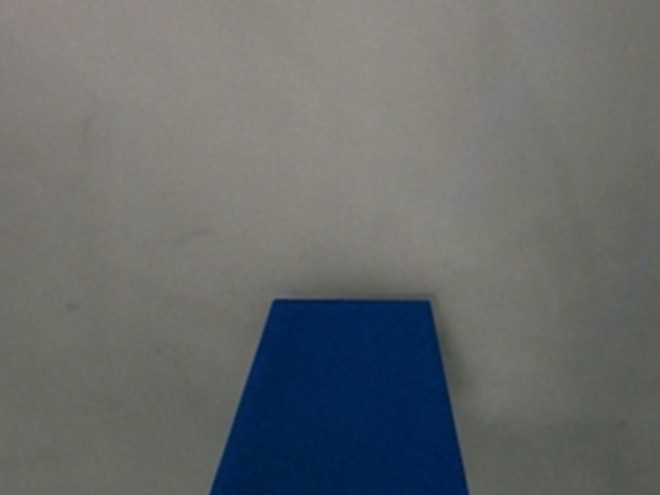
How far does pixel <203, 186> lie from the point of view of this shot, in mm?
roughly 150 mm

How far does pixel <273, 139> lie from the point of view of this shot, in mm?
roughly 142 mm

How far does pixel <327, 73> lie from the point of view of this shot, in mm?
roughly 132 mm

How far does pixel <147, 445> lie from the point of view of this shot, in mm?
roughly 198 mm

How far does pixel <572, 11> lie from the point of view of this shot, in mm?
roughly 120 mm

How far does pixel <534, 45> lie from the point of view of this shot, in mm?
roughly 124 mm

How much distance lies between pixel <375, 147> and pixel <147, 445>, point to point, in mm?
roughly 143 mm

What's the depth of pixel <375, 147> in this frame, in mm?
roughly 140 mm

